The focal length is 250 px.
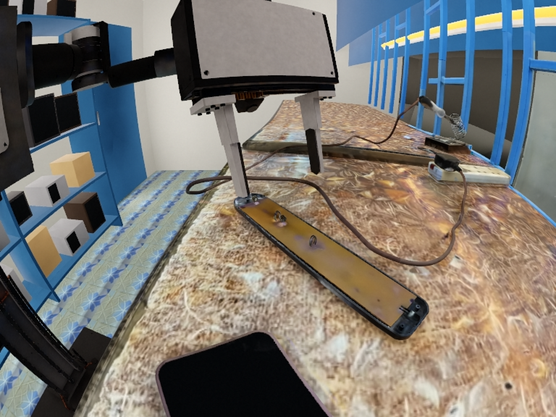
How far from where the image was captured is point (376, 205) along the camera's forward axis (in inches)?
12.12

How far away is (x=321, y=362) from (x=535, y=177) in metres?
1.219

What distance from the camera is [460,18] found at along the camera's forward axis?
1.855 ft

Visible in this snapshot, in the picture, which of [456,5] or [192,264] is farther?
[456,5]

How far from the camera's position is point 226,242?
239 mm

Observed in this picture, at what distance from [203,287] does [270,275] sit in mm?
55

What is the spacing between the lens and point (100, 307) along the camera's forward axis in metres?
1.265

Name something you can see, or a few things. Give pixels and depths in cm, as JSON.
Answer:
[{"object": "white power strip", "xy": [485, 177], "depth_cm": 38.7}, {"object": "brown power cord", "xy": [459, 221], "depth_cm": 26.1}, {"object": "soldering iron stand", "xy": [454, 148], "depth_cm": 51.4}, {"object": "soldering iron handle", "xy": [432, 106], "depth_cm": 47.6}, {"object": "brown circuit board", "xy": [376, 291], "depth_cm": 17.4}]

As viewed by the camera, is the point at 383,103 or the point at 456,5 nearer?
the point at 456,5

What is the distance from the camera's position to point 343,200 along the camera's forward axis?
319 mm

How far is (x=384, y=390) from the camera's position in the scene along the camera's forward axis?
0.371 ft

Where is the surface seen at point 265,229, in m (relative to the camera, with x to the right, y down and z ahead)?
(-0.012, 0.020, 0.245)

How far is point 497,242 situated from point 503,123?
1.333 feet

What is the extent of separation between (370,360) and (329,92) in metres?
0.235

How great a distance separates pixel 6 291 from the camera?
34.6 centimetres

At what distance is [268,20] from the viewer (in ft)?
0.581

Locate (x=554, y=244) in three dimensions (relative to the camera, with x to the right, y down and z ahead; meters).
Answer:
(0.428, 0.055, 0.217)

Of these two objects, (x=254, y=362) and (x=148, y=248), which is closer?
(x=254, y=362)
